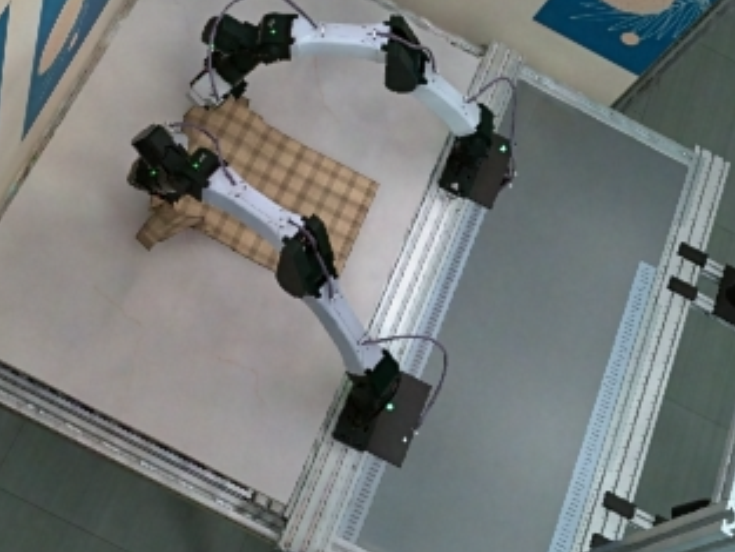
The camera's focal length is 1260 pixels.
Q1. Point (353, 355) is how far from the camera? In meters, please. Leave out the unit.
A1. 2.25

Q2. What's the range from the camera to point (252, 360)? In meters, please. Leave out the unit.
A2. 2.37

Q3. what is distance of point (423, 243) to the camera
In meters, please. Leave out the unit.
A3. 2.59

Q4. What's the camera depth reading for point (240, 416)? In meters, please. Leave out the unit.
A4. 2.32

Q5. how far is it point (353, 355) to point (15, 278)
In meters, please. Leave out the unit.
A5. 0.64

